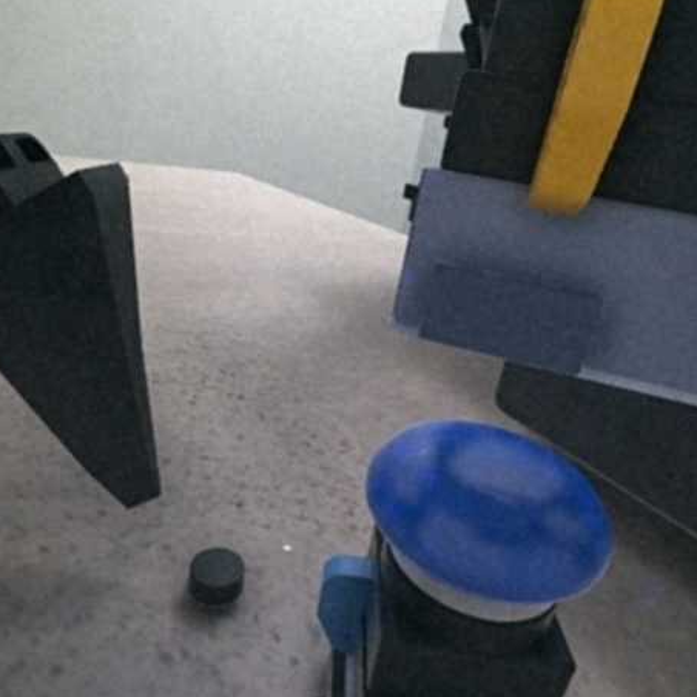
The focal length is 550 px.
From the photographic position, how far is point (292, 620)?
5.49 inches

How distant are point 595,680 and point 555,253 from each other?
126 mm

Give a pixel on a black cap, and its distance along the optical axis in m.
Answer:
(212,569), 0.139 m

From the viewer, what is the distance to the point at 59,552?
147 millimetres

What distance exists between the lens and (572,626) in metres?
0.15

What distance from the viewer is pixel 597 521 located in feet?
0.28

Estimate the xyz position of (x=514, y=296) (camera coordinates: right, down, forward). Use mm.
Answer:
(19, -6, 63)

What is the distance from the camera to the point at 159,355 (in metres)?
0.27

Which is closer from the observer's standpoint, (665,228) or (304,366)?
(665,228)

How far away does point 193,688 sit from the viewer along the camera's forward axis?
0.389ft

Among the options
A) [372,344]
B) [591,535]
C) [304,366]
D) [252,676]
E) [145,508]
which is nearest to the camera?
[591,535]

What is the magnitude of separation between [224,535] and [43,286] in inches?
3.40

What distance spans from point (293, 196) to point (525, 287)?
0.87 m

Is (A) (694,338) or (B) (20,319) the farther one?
(B) (20,319)

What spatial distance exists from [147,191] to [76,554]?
2.133ft

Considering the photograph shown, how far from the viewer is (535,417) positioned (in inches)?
8.32

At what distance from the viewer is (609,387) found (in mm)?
186

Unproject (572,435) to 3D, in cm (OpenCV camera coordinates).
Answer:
(8.0, 3.1, 19.9)
